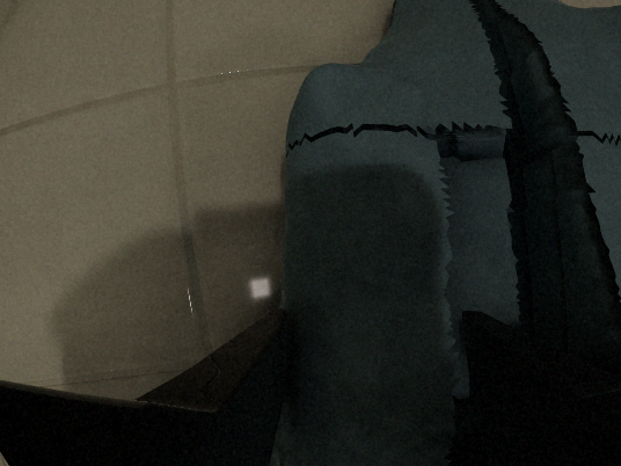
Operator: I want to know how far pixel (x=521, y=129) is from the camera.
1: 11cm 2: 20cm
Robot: 1
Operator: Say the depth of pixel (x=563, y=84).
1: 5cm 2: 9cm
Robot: 2
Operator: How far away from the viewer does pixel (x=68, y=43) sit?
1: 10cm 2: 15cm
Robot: 2
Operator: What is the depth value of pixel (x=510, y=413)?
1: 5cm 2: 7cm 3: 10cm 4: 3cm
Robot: 2
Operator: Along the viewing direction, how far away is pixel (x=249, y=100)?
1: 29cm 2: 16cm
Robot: 2
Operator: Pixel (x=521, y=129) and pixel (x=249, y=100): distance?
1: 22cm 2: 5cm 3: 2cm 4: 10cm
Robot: 4
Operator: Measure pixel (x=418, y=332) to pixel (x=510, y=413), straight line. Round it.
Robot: 3cm.
